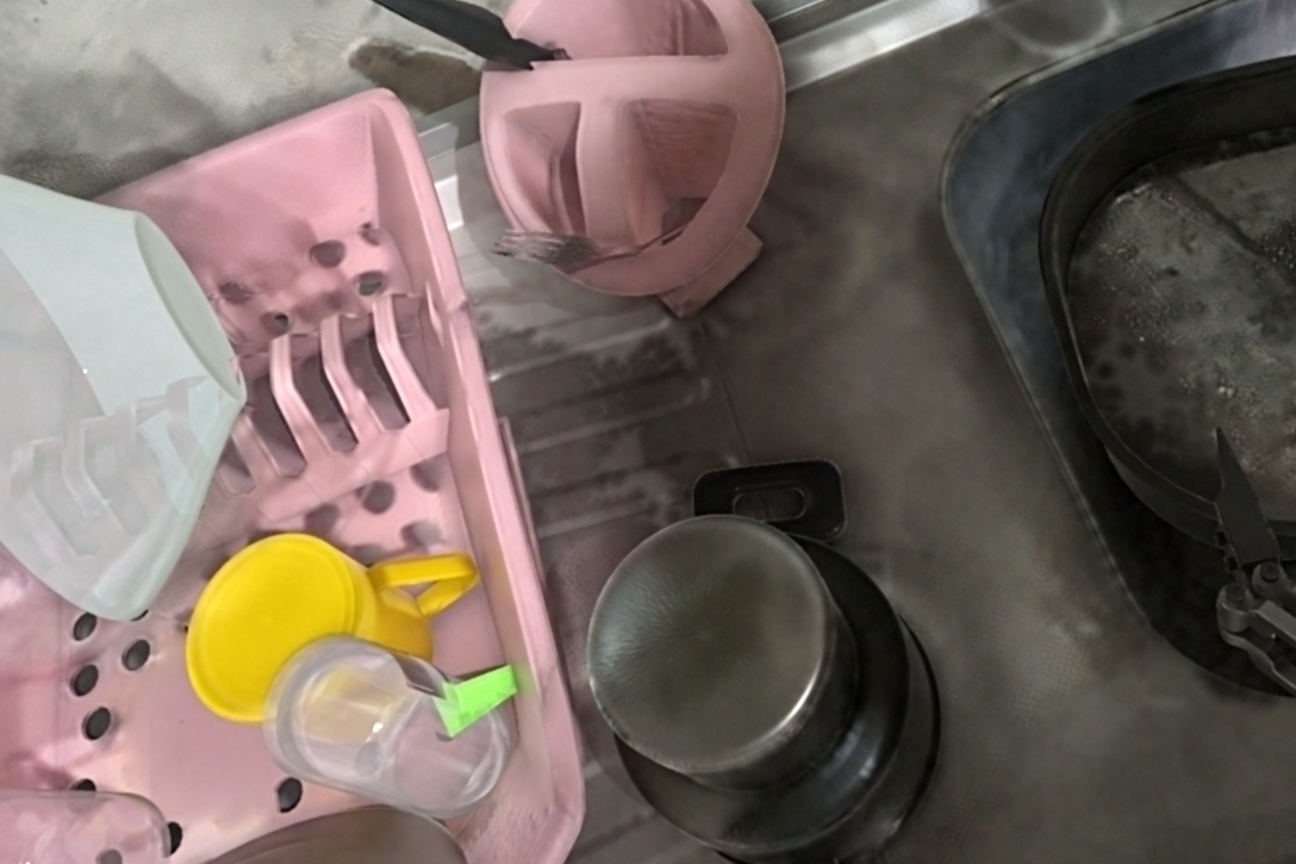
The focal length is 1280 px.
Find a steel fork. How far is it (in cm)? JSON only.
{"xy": [577, 253], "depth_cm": 56.5}
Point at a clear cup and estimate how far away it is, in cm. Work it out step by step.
Pixel: (360, 732)
Edge pixels: (374, 800), (401, 653)
Size in pixels = sqrt((401 - 374)^2 + (800 - 653)^2) = 149 px
Real size ≈ 5.8 cm
Depth = focal length * real size / size in pixels = 1280 * 5.8 / 149 = 49.8 cm
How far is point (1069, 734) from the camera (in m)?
0.539
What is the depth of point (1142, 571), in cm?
66.6
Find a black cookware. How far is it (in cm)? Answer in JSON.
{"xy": [824, 737], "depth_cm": 46.3}
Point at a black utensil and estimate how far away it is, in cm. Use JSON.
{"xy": [419, 8], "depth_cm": 58.6}
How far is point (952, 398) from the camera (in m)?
0.623
